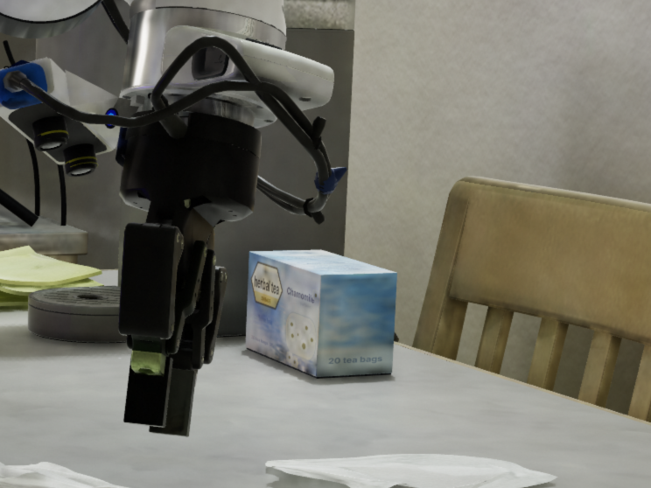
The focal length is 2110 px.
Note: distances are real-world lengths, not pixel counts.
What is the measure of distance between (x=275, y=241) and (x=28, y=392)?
334mm

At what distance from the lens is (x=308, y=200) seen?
1.195m

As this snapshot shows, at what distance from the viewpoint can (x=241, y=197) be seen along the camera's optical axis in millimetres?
1155

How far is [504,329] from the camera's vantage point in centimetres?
172.6

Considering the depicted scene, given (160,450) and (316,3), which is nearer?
(160,450)

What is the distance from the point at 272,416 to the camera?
1.455 metres

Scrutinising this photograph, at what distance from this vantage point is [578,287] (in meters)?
1.660

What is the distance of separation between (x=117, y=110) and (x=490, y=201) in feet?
2.076

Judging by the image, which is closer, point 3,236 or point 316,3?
point 316,3

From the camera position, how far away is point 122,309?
1106 millimetres

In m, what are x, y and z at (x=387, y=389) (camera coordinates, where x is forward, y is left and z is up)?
(1.568, -0.046, -0.108)

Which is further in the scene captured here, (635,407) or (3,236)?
(3,236)

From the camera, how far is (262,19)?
1.159m

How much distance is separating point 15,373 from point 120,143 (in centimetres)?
43.4

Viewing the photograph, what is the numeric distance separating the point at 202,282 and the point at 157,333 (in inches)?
3.06

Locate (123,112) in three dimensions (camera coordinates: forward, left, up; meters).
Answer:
(1.174, 0.112, 0.073)

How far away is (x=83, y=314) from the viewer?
169.4 cm
